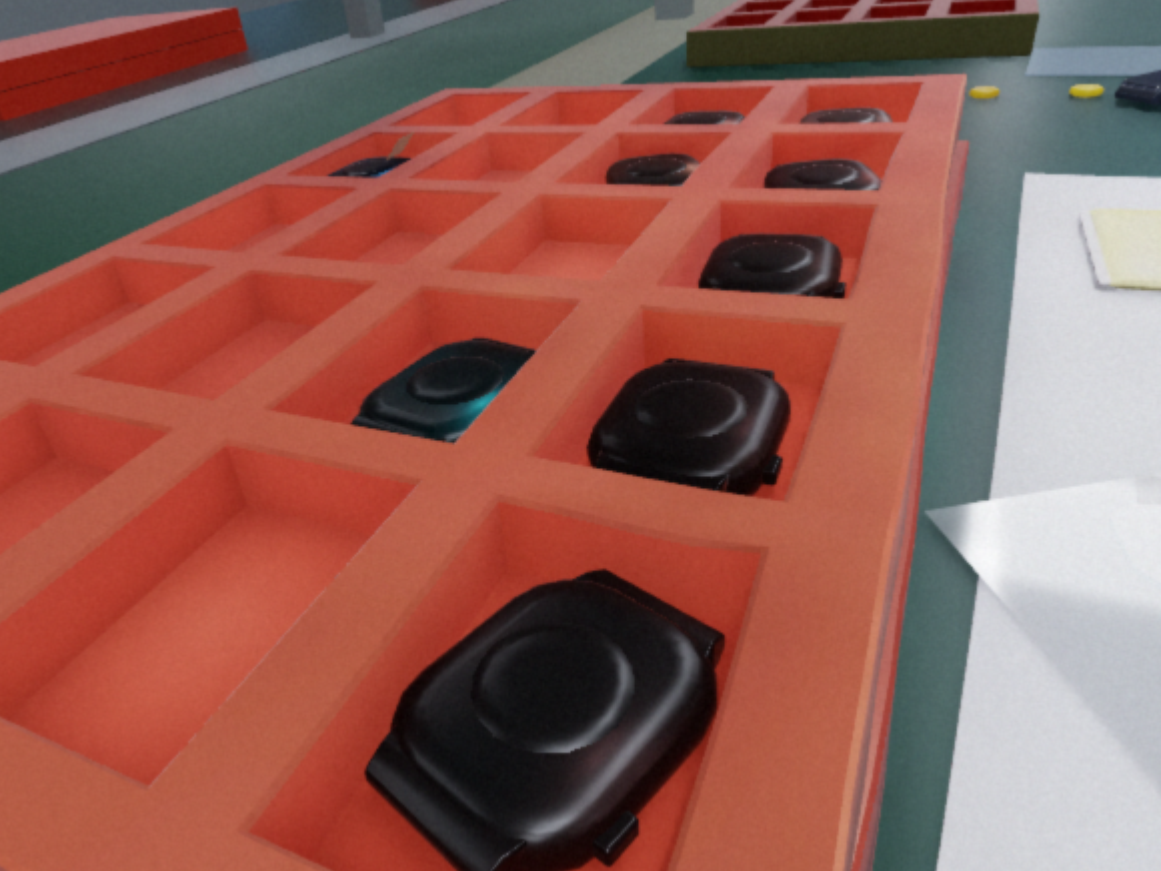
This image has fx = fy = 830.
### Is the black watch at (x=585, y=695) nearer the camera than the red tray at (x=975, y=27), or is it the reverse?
the black watch

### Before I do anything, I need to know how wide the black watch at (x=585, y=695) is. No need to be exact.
2 inches

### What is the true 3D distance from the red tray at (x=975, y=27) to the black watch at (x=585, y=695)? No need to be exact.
31 inches

